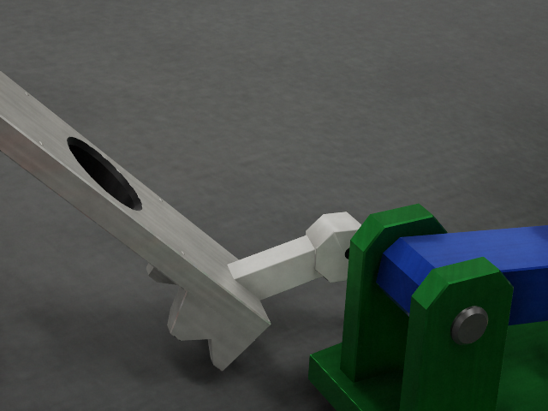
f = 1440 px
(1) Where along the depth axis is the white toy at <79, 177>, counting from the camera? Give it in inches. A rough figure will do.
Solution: I'd say 13 in.
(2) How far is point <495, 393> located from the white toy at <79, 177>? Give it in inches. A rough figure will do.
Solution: I get 4 in.
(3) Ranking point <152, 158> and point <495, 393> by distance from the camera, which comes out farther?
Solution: Point <152, 158> is the more distant one.
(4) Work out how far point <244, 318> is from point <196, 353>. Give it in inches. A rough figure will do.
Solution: It comes to 1 in.
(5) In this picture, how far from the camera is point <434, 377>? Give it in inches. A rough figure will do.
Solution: Estimated at 13 in.
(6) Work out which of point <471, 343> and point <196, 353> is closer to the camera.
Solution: Point <471, 343> is closest.
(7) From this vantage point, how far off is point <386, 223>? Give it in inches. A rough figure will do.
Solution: Depth: 13 in.
